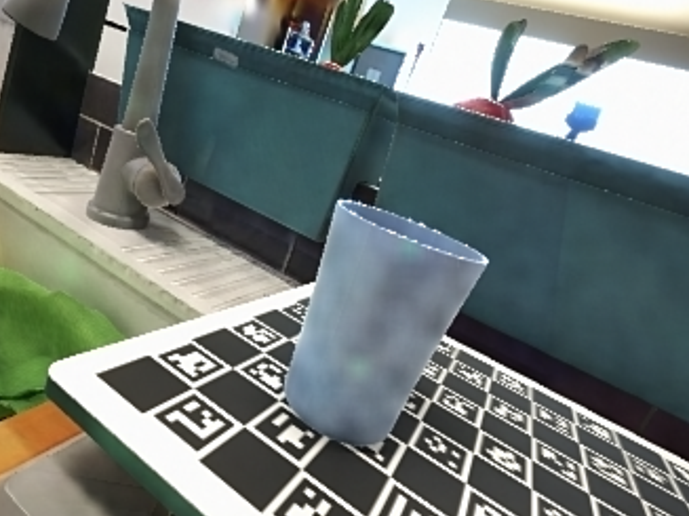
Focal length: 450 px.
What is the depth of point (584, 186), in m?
0.24
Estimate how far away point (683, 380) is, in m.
0.23
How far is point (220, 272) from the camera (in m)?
0.35
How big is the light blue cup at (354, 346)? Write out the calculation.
Physical span ≈ 7.8 cm
Edge pixels: (313, 429), (417, 223)
Apparent span = √((417 − 313)² + (429 − 223)²) = 231 px
